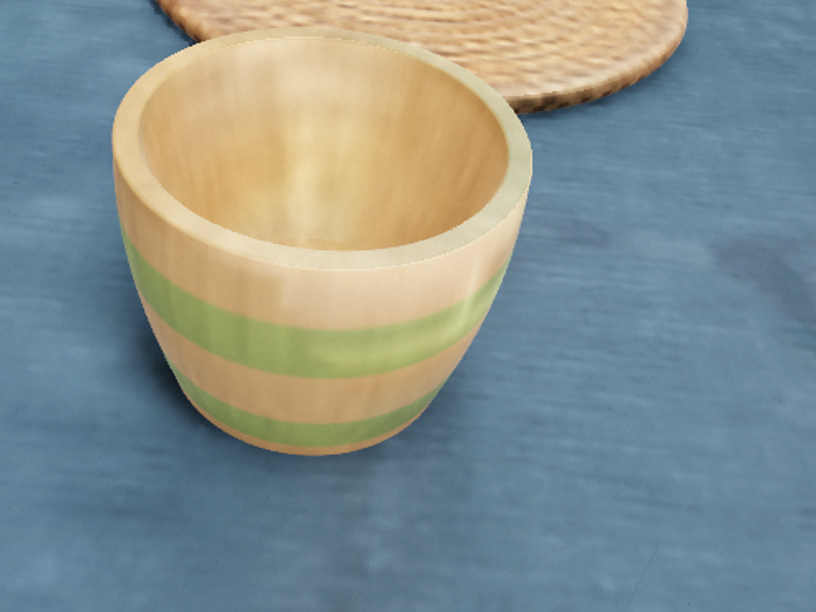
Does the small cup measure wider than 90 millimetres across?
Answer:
No.
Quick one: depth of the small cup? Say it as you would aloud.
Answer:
One hundred fifty-nine millimetres.
